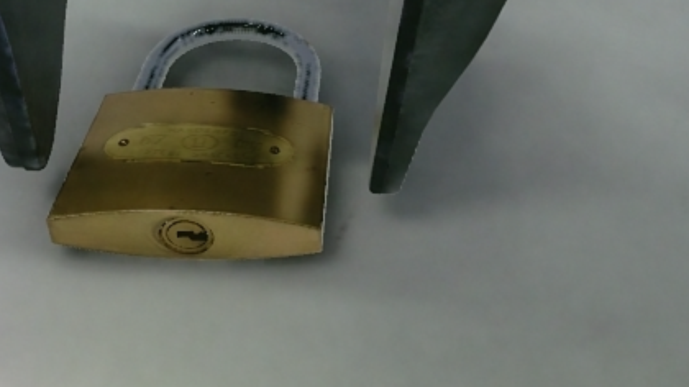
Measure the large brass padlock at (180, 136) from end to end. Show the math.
Physical size: about 6.7 cm
Edges: (88, 128), (331, 149)
Size in pixels = sqrt((331 - 88)^2 + (149 - 128)^2) = 244 px
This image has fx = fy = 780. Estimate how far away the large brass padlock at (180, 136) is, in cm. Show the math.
Depth = focal length * physical size / size in pixels = 780 * 6.7 / 244 = 21.4 cm
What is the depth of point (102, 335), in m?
0.18
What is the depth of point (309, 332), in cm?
19.0
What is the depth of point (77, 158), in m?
0.21
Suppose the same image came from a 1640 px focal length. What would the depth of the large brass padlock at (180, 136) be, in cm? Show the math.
Depth = focal length * physical size / size in pixels = 1640 * 6.7 / 244 = 45.0 cm
